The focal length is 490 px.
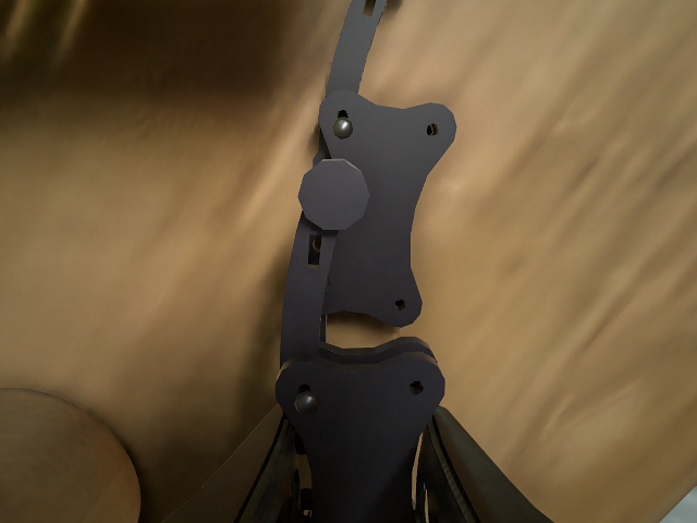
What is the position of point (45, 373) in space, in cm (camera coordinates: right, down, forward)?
(-8.1, 3.0, 13.0)

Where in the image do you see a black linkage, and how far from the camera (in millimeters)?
(326, 398), 82 millimeters

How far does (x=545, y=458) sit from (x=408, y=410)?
6.9cm

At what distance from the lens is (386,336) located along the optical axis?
0.405 feet

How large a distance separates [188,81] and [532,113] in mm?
78

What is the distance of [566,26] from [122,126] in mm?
102

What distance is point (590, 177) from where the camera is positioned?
0.367ft

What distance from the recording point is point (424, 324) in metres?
0.122

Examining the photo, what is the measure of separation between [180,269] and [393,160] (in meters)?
0.060

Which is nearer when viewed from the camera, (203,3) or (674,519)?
(203,3)

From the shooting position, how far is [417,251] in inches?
4.63

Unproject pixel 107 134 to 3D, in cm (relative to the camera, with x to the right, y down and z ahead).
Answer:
(-5.6, -3.0, 11.4)

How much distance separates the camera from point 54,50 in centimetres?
10.9

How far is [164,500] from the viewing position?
13.8cm

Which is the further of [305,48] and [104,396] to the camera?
[104,396]

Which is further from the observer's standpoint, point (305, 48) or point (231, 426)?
point (231, 426)

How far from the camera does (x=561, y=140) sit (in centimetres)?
11.0

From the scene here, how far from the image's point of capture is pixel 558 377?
0.124 metres
